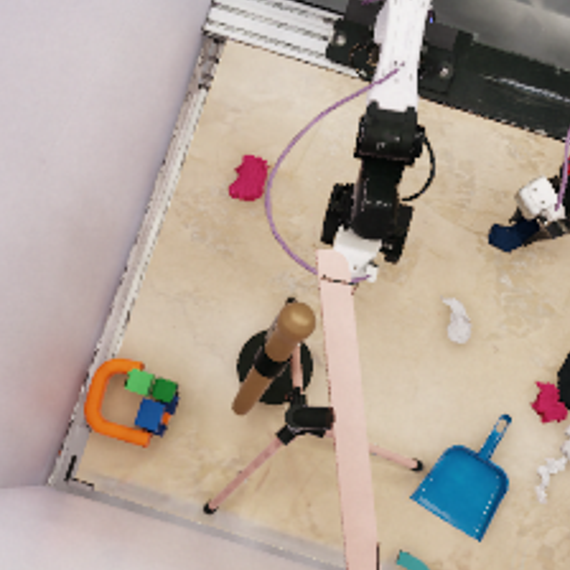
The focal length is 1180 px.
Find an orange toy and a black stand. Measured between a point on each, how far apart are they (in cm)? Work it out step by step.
Orange toy: pixel (105, 372), depth: about 172.3 cm
Black stand: pixel (265, 377), depth: about 156.1 cm
Offset in the image plane: about 24.4 cm
Depth offset = 172.3 - 156.1 = 16.2 cm
Distance = sqrt(offset in the image plane^2 + depth offset^2) = sqrt(24.4^2 + 16.2^2) = 29.3 cm
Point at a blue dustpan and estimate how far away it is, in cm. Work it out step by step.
Pixel: (464, 497)
Opposite edges: (444, 521), (511, 420)
Apparent span = sqrt((511 - 444)^2 + (521 - 420)^2) = 121 px
Real span: about 17.7 cm
Distance from the camera = focal length * real span / apparent span = 1180 * 17.7 / 121 = 172.6 cm
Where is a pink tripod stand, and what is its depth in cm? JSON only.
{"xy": [344, 360], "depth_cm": 135.2}
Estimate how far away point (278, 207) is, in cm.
181.7
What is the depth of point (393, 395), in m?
1.768
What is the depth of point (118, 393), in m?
1.755
